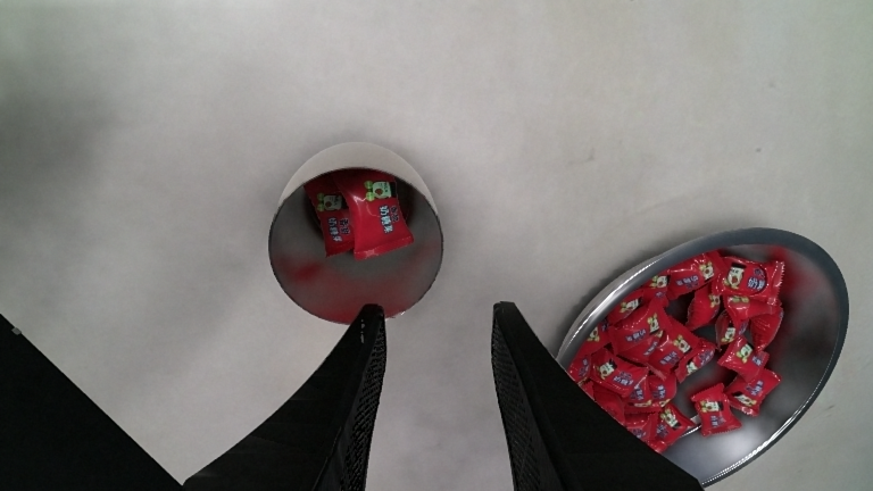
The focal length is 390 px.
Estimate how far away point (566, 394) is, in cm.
8.4
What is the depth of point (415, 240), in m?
0.206
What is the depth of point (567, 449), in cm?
6.9
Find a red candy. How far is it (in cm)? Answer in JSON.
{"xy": [688, 365], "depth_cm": 29.1}
